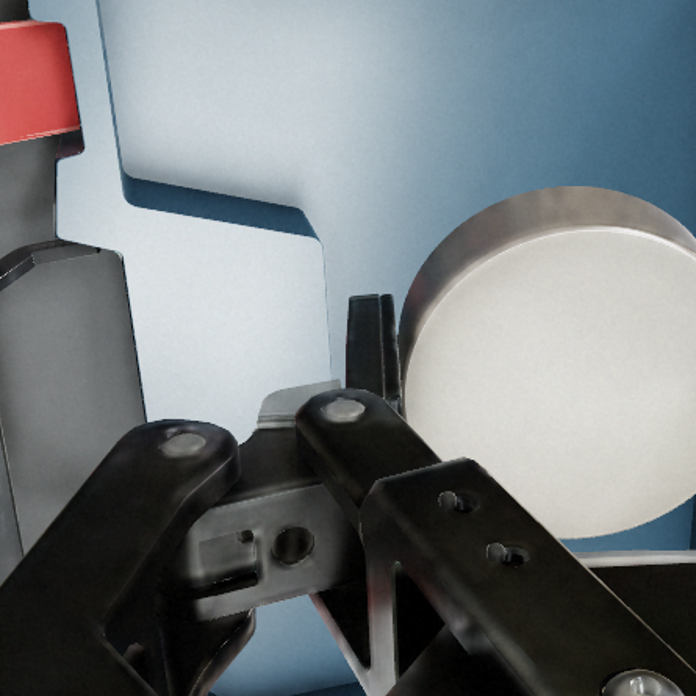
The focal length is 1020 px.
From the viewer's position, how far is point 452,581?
0.086 meters

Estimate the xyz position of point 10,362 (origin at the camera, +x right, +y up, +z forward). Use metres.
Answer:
(-0.131, -0.005, 0.401)

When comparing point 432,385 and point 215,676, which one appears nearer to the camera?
point 215,676

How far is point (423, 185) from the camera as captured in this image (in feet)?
1.295

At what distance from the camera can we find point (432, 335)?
0.150m

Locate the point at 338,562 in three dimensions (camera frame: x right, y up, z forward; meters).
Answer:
(-0.001, -0.025, 0.123)

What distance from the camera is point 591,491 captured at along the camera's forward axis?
0.161 metres

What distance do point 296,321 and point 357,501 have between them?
0.864 feet

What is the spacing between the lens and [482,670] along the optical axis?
8.2 cm

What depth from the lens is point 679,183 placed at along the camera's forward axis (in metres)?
0.418

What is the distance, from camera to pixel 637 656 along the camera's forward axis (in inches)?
2.98

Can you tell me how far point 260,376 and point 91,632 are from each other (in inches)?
11.23

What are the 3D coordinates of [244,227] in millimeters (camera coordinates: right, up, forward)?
(-35, 41, 348)

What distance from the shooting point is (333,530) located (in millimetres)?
121

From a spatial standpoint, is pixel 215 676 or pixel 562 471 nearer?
pixel 215 676

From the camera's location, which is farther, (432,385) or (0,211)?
(0,211)

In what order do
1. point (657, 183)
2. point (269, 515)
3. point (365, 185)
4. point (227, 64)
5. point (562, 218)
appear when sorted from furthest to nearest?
point (657, 183) > point (365, 185) > point (227, 64) > point (562, 218) > point (269, 515)

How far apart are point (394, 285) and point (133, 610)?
1.048 ft

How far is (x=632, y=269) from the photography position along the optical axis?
144 millimetres

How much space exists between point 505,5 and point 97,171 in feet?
0.531

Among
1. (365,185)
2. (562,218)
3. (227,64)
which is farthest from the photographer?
(365,185)

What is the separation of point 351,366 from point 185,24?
24.9cm
